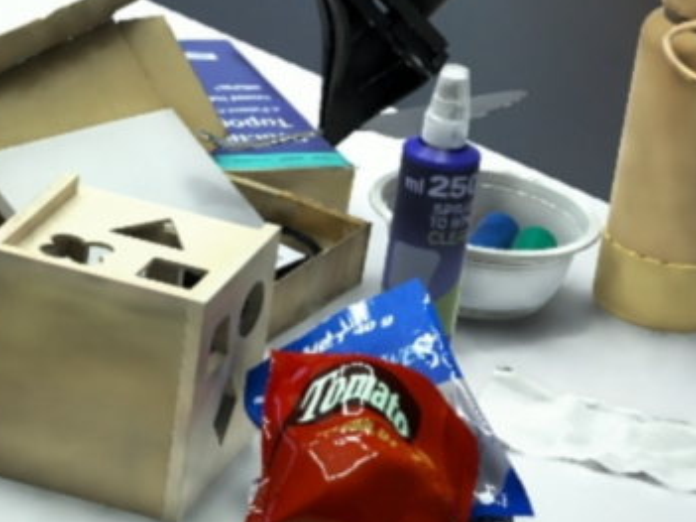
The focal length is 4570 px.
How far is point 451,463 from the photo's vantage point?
103.61 inches

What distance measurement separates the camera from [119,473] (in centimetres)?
266.4

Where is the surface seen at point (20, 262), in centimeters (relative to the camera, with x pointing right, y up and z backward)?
(-18.9, -0.1, -263.9)

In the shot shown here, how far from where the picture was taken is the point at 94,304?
2633 mm

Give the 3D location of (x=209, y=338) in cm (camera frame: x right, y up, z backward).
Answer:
(-8.0, -4.5, -263.7)

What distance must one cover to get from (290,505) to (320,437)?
0.047 metres

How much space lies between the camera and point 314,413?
2629 millimetres

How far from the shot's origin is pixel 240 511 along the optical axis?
8.851 ft

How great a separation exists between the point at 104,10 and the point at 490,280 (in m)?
0.316

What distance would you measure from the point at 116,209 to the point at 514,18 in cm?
194.4

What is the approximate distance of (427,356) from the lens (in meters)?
2.704

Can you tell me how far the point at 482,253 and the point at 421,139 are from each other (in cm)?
10.1

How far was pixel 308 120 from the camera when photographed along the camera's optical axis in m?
3.317

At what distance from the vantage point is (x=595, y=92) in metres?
4.614
